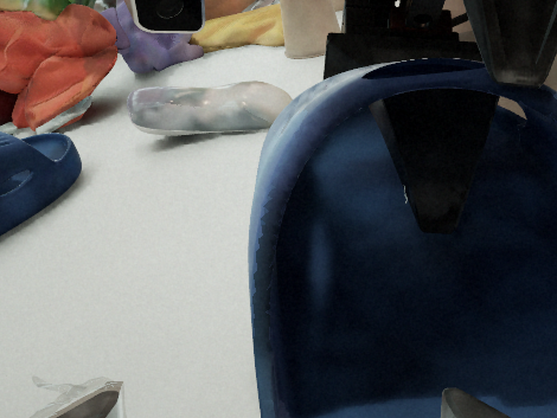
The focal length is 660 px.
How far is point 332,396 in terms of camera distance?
148mm

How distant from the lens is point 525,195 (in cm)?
21.1

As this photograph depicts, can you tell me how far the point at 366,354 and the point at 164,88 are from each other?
497 mm

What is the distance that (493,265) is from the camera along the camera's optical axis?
184mm

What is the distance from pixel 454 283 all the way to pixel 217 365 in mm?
179

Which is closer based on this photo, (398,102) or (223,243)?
(398,102)

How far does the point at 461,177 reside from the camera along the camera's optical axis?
18.4cm

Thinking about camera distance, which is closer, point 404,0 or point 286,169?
point 286,169

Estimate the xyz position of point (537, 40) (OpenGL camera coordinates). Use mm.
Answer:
(49, 32, -125)

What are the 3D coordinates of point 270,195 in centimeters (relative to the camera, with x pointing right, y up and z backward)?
(-0.2, 0.3, -12.9)

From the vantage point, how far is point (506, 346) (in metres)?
0.16

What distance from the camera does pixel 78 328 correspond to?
1.274 ft

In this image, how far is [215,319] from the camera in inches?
14.32

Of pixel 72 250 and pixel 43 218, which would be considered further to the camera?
pixel 43 218

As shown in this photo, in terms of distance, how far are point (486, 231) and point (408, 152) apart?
36mm

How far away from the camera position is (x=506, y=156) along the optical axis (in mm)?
231

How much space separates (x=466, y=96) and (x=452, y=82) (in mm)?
81
